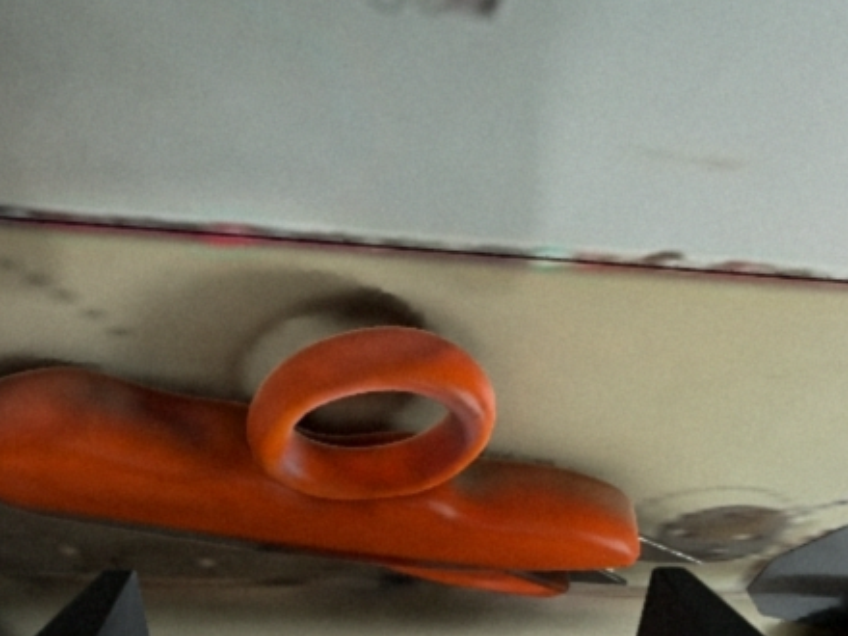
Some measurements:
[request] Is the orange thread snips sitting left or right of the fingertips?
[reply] left
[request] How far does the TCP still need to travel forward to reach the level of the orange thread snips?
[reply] 3.7 cm
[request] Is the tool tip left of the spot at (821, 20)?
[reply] yes
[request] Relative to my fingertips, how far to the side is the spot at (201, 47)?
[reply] 1.8 cm left
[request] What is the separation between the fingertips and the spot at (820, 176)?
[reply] 6.4 cm
